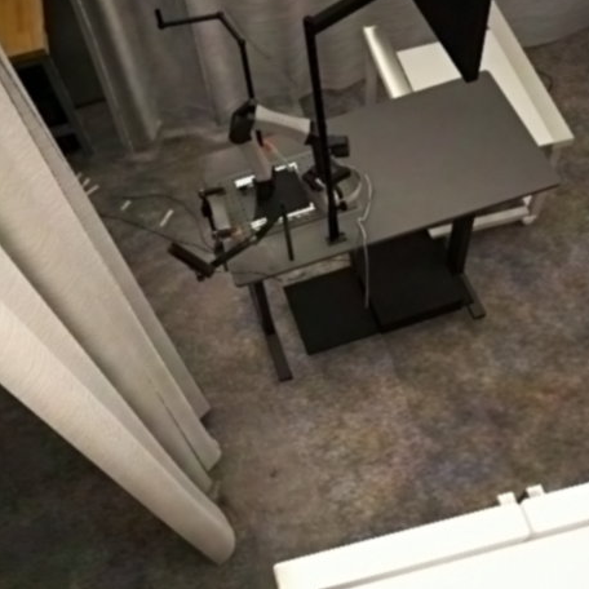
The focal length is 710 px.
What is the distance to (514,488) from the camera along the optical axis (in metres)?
2.988

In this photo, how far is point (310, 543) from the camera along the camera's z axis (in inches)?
115.48

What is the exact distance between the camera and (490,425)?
3.142m

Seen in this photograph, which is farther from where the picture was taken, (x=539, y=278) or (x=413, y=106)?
(x=539, y=278)

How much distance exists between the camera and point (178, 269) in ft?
12.222

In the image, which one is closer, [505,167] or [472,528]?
[472,528]

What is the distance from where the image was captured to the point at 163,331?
261.5 centimetres

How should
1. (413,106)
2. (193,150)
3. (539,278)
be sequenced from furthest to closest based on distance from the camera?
(193,150) > (539,278) > (413,106)

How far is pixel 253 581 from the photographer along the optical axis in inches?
112.92

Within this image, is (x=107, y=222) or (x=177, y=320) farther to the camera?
(x=107, y=222)

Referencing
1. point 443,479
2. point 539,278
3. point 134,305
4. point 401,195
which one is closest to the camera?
point 134,305

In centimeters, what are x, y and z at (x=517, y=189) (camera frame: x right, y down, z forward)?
(78.7, -37.0, 255.7)

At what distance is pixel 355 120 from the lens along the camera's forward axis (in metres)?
2.806

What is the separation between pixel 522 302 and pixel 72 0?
2547 mm

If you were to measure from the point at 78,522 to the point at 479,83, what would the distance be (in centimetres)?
250.2

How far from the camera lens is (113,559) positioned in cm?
295.8

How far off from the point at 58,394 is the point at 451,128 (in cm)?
189.5

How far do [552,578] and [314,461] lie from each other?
6.116 feet

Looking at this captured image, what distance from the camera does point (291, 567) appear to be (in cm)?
131.6

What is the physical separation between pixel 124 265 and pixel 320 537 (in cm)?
147.4

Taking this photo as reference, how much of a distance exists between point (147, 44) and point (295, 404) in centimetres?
204.4

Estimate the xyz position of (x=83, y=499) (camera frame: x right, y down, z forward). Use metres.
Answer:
(-0.954, 0.924, 3.110)

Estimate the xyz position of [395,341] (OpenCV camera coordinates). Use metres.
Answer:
(0.485, 0.227, 3.398)
